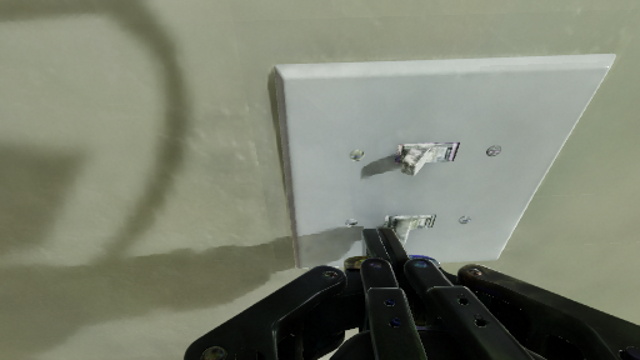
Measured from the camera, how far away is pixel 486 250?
0.632ft

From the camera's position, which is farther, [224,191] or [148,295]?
[148,295]

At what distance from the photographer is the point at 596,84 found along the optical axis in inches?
4.85

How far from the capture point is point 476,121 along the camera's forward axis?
0.438 feet

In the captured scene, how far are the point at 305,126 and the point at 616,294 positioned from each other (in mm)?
279

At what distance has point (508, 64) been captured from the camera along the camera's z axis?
0.118 meters

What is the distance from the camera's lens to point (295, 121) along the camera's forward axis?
12.9 cm

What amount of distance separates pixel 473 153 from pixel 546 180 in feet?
0.163

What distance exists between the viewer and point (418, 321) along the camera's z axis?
123 mm

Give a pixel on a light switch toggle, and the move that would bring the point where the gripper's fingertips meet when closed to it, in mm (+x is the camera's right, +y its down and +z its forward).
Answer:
(408,166), offset (7, -39, -35)

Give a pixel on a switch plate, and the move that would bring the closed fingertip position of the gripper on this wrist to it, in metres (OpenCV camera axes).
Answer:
(326, 180), offset (-0.026, -0.034, -0.017)

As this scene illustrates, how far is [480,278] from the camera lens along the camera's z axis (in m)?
0.113

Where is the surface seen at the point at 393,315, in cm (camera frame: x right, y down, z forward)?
(1.9, 3.6, 8.6)

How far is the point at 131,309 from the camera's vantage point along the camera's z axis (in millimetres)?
228

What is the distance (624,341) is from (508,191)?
0.286ft

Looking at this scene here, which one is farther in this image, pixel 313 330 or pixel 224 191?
pixel 224 191

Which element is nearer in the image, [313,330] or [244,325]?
[244,325]

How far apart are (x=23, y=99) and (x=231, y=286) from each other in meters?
0.147

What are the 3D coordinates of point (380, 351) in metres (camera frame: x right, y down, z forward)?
(0.014, 0.039, 0.075)
